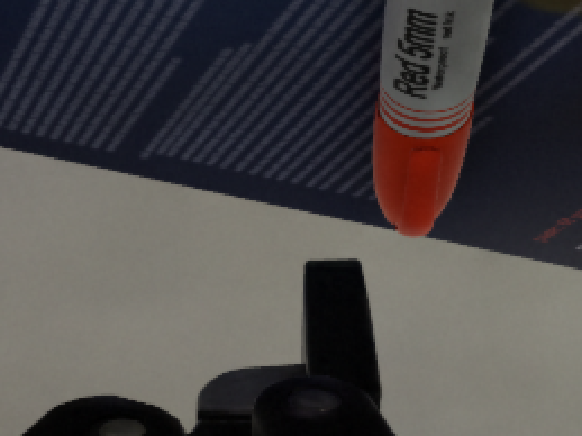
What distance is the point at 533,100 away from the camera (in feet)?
1.01

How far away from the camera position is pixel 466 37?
254 millimetres

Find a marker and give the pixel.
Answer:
(441,16)

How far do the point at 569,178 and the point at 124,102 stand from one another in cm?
11.9

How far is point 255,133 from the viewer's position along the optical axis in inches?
12.77

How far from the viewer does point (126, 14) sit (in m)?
0.28

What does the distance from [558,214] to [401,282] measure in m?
0.17

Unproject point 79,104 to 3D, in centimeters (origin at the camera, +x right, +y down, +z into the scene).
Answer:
(-5.1, -2.7, 31.3)

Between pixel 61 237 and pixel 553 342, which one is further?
pixel 61 237

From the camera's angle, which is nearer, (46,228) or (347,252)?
(347,252)

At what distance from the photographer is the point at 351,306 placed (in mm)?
152

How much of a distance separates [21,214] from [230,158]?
29.2 cm

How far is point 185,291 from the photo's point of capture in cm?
56.3

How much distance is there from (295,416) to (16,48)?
0.19 meters

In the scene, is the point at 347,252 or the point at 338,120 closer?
the point at 338,120

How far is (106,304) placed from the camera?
1.877 feet

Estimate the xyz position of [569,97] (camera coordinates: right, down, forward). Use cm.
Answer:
(6.6, -2.8, 30.6)

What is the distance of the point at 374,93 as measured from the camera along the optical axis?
30.5 cm
